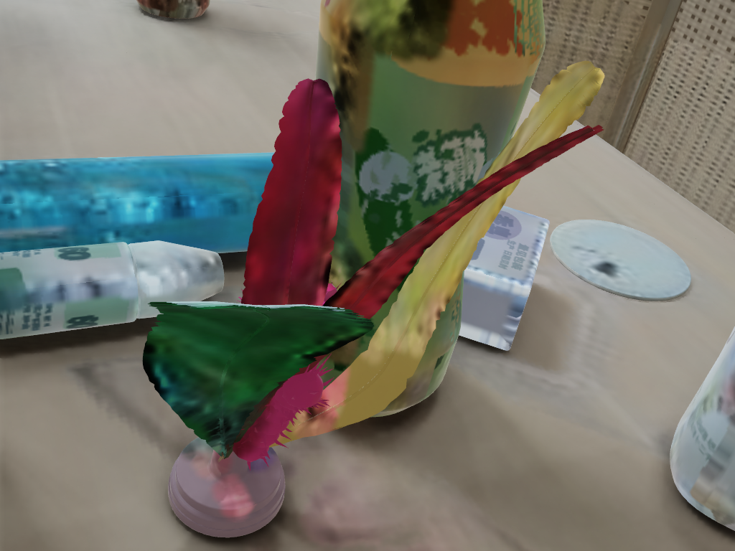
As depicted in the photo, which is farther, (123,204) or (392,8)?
(123,204)

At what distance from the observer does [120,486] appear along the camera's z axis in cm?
25.0

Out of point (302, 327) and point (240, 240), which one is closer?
point (302, 327)

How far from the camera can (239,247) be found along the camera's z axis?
0.356 m

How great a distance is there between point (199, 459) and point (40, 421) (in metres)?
0.061

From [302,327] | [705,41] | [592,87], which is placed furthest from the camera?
[705,41]

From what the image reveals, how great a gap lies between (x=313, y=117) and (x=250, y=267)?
0.041 meters

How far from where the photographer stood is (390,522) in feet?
0.838

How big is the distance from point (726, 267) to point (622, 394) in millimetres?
153

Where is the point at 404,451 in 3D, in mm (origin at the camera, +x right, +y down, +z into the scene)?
(13, 63, 283)

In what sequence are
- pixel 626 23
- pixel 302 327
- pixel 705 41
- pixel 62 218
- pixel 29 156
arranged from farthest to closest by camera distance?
pixel 626 23, pixel 705 41, pixel 29 156, pixel 62 218, pixel 302 327

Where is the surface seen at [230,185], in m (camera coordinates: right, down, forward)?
(-0.059, -0.039, 0.341)

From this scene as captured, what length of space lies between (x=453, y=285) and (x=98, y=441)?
14.0 cm

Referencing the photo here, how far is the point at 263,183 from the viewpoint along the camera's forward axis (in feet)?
1.137

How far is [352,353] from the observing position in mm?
267

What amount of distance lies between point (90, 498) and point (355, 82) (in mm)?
150

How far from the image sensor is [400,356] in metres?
0.212

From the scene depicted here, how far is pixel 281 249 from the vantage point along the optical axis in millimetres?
204

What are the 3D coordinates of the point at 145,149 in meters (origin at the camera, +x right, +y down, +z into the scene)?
(-0.124, -0.070, 0.439)

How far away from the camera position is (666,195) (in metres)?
0.507

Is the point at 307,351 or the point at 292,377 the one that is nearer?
the point at 307,351

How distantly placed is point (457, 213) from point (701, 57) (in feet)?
4.931

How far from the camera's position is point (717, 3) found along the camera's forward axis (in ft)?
4.687
